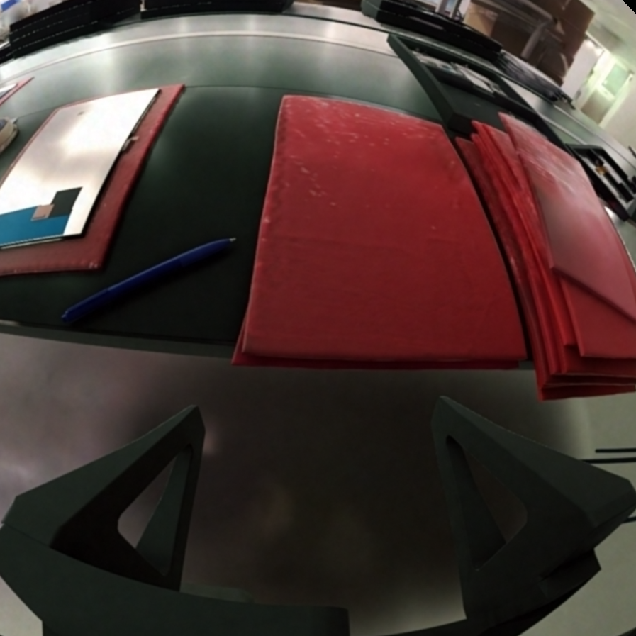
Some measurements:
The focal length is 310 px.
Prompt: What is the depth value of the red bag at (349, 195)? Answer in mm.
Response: 228 millimetres

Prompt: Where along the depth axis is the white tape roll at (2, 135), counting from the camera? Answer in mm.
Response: 204 millimetres

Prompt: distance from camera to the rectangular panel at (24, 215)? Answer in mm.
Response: 179 millimetres

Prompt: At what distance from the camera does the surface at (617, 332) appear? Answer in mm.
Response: 192 millimetres

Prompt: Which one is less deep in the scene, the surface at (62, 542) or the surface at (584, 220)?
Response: the surface at (62, 542)

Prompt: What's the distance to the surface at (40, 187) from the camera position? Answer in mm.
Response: 194 millimetres

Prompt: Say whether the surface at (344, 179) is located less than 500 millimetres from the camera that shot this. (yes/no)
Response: yes

